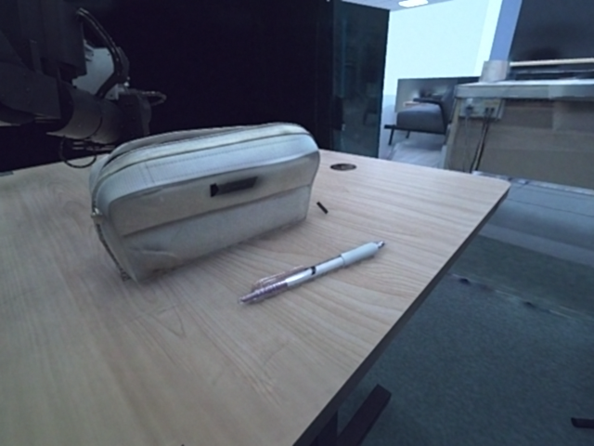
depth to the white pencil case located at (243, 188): 10 inches
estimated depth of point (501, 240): 57 inches
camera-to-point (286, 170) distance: 11 inches
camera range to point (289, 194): 12 inches
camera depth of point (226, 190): 10 inches
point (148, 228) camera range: 9 inches
